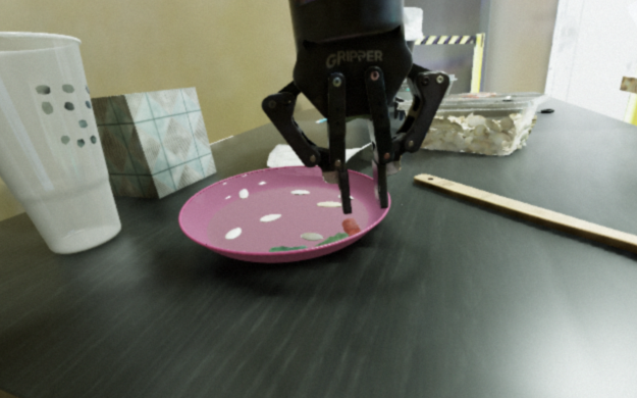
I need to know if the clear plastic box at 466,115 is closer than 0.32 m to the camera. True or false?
false
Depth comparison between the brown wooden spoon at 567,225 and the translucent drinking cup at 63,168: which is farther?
the translucent drinking cup
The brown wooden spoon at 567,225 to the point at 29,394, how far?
about 0.332 m
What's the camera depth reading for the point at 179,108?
about 0.423 m
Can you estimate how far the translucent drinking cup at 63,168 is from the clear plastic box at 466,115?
about 0.444 m
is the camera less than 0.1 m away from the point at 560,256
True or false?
false
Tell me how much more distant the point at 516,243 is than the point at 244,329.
about 0.046 m
